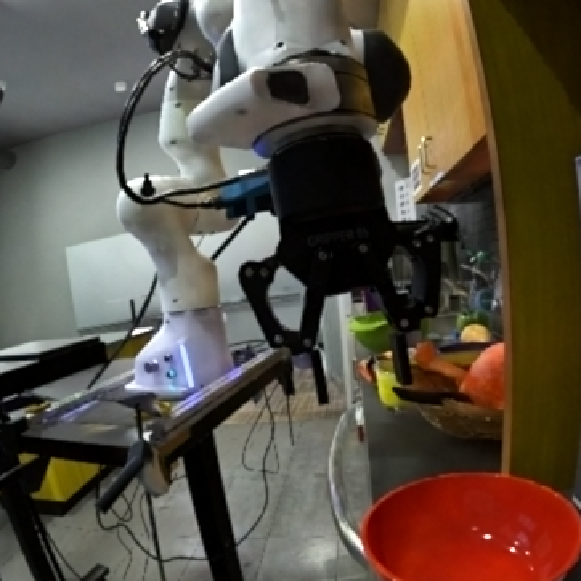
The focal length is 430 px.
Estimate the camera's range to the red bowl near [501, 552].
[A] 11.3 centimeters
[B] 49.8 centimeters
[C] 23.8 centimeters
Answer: C
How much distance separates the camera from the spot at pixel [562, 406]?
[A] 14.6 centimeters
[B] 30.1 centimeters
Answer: B
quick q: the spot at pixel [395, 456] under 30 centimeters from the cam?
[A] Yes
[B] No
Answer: B
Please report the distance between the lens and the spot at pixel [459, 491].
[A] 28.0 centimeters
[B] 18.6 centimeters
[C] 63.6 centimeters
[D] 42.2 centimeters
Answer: A
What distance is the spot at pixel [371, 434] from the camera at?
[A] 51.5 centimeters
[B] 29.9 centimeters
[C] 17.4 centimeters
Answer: A
